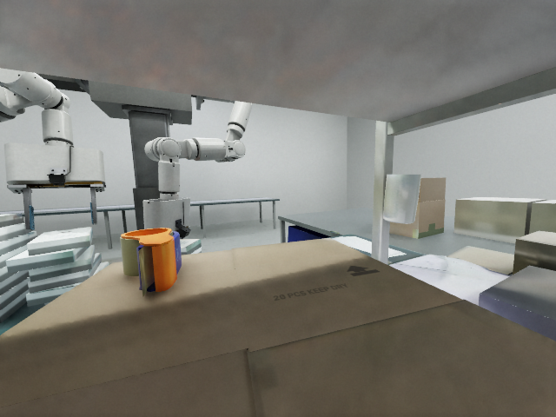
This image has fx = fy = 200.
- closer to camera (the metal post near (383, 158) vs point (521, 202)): The metal post near (383, 158).
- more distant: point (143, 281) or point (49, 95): Point (49, 95).
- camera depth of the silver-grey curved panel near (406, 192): 19.4 inches.
